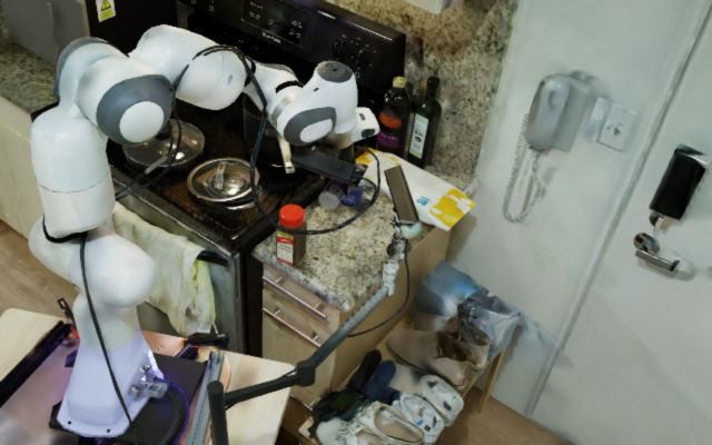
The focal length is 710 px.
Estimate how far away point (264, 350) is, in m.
2.00
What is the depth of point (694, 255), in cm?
170.6
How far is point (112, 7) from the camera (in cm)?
205.5
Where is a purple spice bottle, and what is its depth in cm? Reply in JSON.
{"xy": [338, 190], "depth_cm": 159.7}
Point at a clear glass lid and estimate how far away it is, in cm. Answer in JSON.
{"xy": [217, 186], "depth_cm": 173.0}
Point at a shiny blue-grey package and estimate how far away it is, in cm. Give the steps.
Position in the image: (443, 294)
Edge pixels: (418, 282), (511, 337)
Span in the image = √((511 − 418)² + (337 − 282)²) = 108 px
Real span ≈ 30.2 cm
Distance from the camera = focal length × real span / span in the image = 710 × 30.2 / 108 = 198.5 cm
